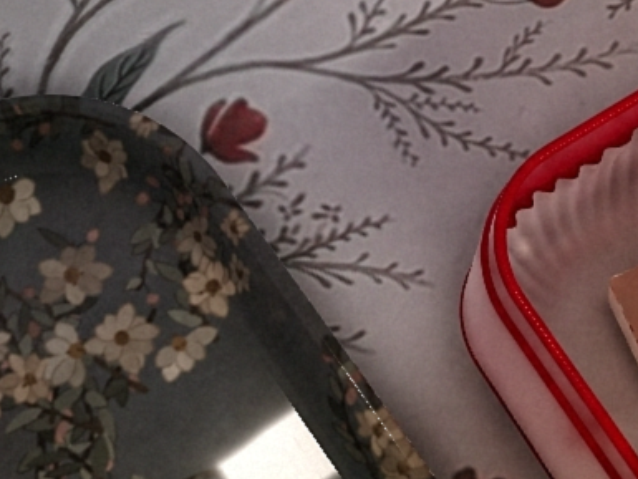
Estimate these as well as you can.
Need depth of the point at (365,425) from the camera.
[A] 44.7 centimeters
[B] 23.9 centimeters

B

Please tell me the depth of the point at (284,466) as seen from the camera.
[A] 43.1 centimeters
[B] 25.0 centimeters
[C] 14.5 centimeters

B

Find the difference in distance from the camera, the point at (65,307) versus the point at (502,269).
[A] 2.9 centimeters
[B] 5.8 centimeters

B

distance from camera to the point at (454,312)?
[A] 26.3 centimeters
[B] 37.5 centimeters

A

